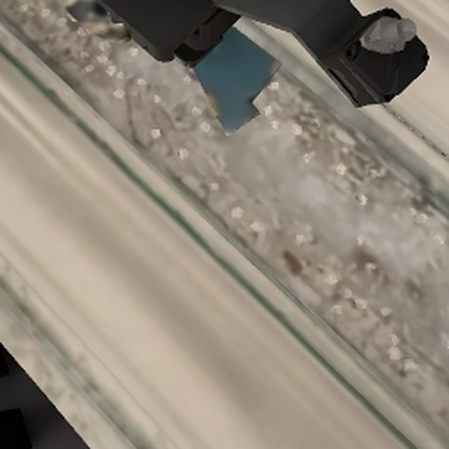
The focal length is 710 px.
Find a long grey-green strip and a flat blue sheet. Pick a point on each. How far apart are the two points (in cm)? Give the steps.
Long grey-green strip: pixel (78, 114), depth ≈ 40.9 cm
Flat blue sheet: pixel (245, 78), depth ≈ 36.8 cm
Difference across the image ≈ 9.3 cm
Depth difference = 40.9 − 36.8 = 4.1 cm
Straight-line distance = √(difference across the image² + depth difference²) = √(9.3² + 4.1²) = 10.2 cm
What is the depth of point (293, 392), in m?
0.354
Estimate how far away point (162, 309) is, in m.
0.371
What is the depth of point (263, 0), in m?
0.267
